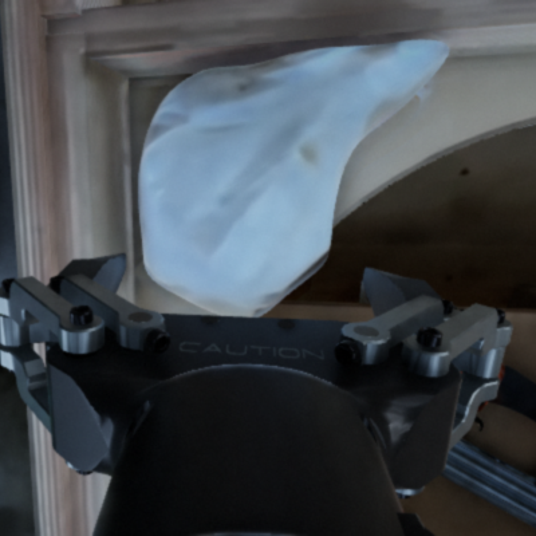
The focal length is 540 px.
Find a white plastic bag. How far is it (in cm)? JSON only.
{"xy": [249, 127], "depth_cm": 22.9}
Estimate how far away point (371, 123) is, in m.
0.23
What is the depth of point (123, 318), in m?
0.12
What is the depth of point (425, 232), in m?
0.63
